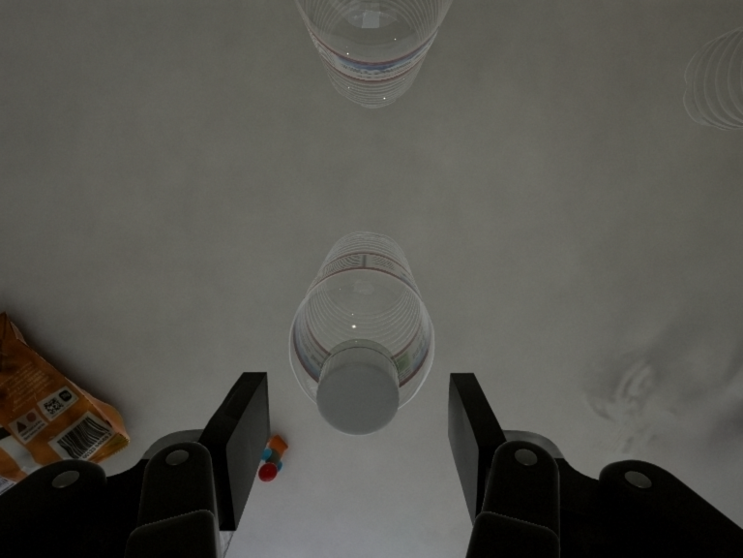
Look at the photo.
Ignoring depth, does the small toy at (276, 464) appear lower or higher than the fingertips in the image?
lower

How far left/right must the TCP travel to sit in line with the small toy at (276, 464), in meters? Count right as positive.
-0.070

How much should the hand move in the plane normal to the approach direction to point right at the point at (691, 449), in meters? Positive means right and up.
[0.272, -0.162]

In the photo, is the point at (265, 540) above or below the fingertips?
below

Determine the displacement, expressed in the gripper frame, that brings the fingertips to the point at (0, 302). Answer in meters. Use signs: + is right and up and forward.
[-0.282, -0.034, 0.204]

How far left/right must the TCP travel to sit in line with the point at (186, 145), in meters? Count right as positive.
-0.128

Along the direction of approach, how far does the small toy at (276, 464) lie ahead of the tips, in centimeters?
17.6

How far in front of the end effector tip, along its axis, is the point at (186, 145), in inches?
8.1

